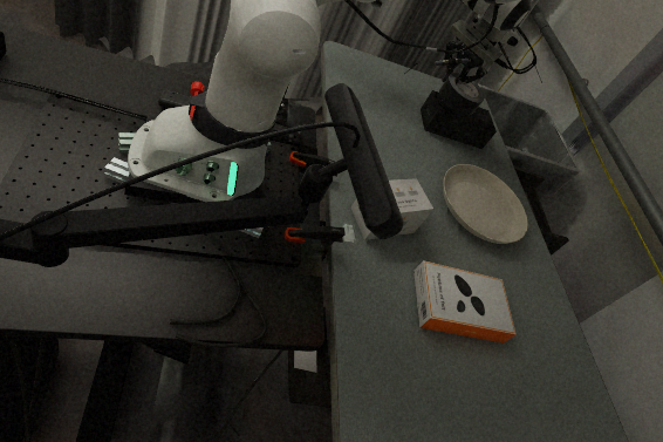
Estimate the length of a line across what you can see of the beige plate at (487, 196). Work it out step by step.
Actual size ≈ 25.0 cm
Edges: (448, 168), (520, 240)
Apparent size = √((520 − 448)² + (240 − 168)²) = 102 px
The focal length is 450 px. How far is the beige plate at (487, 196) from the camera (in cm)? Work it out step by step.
Depth = focal length × actual size / apparent size = 450 × 25.0 / 102 = 110.3 cm
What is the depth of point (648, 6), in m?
1.534
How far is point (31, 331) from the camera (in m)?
0.580
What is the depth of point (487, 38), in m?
1.118
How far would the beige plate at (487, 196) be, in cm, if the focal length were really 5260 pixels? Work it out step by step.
Depth = focal length × actual size / apparent size = 5260 × 25.0 / 102 = 1289.2 cm
